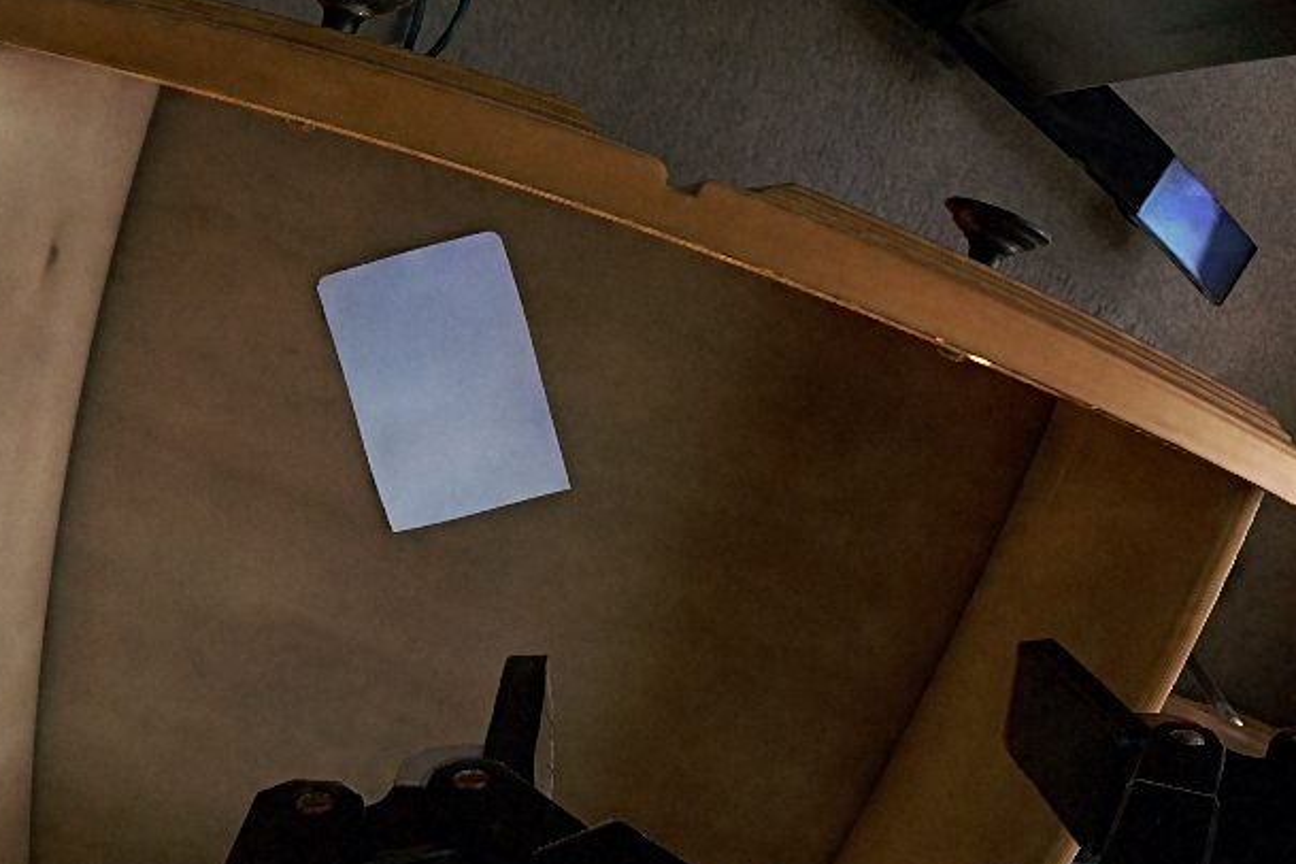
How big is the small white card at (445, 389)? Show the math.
Real size: about 8.6 cm
Opposite edges: (406, 251), (480, 511)
Apparent size = sqrt((480 - 406)^2 + (511 - 251)^2) = 270 px
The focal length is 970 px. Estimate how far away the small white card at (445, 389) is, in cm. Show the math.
Depth = focal length * real size / apparent size = 970 * 8.6 / 270 = 30.9 cm
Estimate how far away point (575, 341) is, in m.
0.300
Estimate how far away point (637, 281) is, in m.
0.296
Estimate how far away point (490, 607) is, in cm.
32.3
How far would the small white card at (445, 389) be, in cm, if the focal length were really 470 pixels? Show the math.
Depth = focal length * real size / apparent size = 470 * 8.6 / 270 = 15.0 cm
